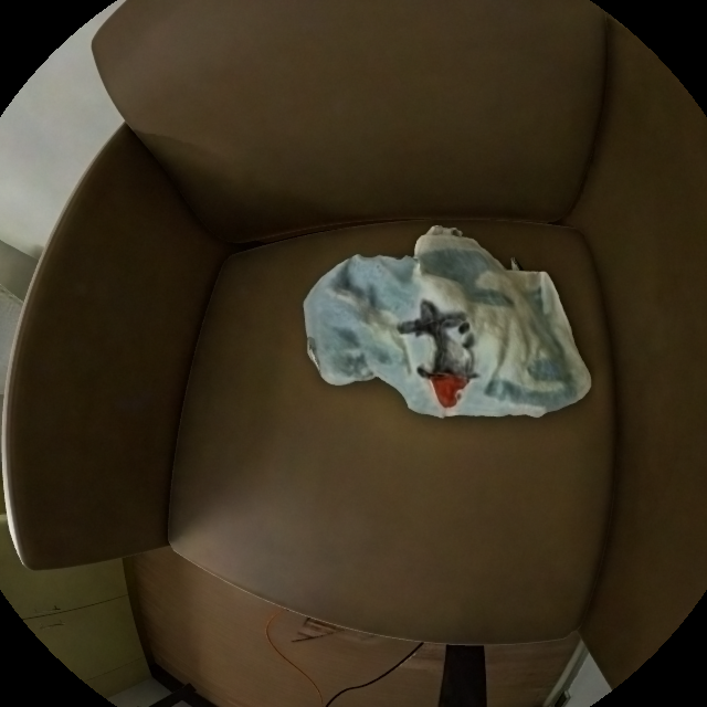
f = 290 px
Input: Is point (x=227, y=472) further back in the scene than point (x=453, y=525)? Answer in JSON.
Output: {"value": true}
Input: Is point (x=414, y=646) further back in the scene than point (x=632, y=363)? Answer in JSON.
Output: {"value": true}
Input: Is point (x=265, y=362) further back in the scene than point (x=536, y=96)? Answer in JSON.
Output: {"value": true}
